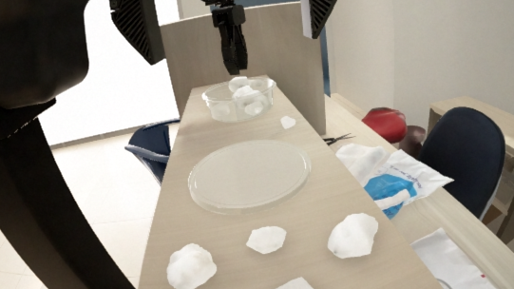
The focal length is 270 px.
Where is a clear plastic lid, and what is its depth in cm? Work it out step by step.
Position in the image: (280, 163)
Edges: (189, 189), (311, 165)
Apparent span = √((311 - 189)² + (189 - 165)²) = 124 px
True span ≈ 15.2 cm
Depth = focal length × true span / apparent span = 270 × 15.2 / 124 = 33.1 cm
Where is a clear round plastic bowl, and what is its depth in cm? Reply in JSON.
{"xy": [242, 108], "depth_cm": 48.9}
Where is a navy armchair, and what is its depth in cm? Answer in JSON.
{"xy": [151, 137], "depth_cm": 138.8}
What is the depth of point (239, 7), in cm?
60.9
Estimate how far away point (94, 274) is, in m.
0.458
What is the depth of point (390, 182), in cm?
63.9
